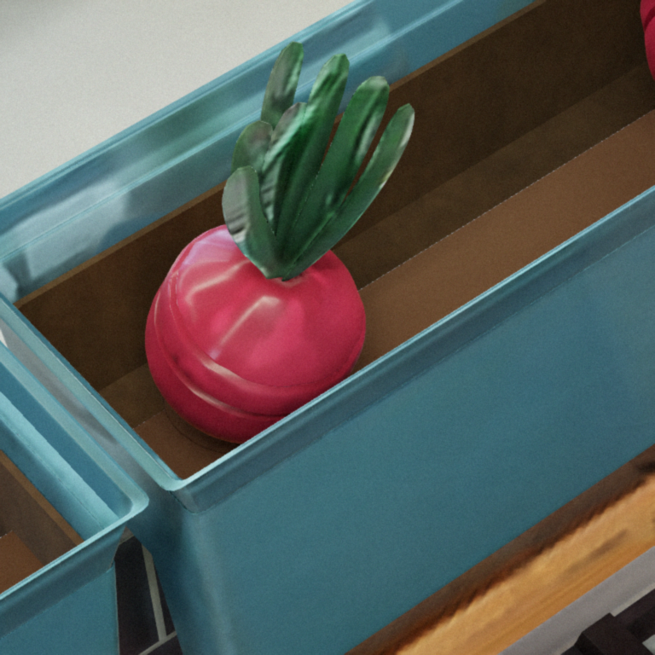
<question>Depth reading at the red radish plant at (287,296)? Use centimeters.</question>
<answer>57</answer>
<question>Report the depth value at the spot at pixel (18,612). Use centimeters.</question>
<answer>53</answer>
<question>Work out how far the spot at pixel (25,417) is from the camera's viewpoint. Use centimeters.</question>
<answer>56</answer>
